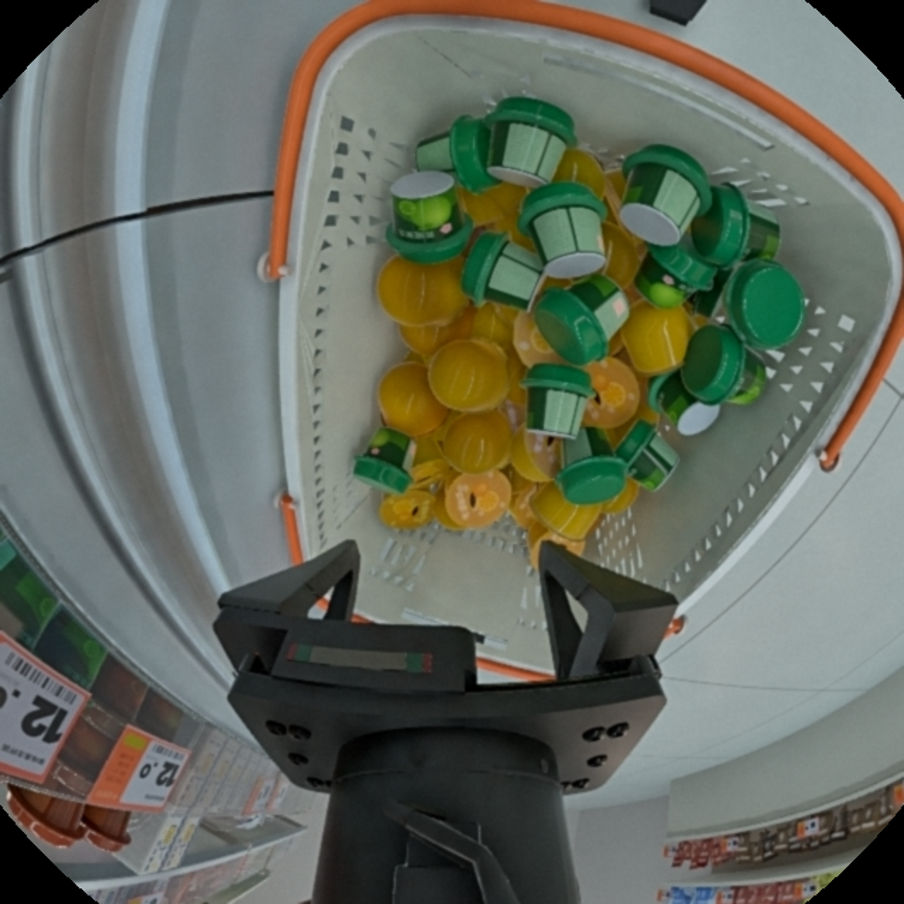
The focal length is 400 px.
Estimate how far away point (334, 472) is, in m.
0.330
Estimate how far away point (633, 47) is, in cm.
8.5
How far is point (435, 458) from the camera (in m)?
0.381
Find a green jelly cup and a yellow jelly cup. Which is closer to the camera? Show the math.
Green jelly cup: at (561, 394), depth ≈ 26.9 cm
Yellow jelly cup: at (468, 454), depth ≈ 33.5 cm
Comparison: 26.9 < 33.5
Closer to the camera: green jelly cup
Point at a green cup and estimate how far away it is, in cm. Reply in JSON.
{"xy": [767, 312], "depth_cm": 17.3}
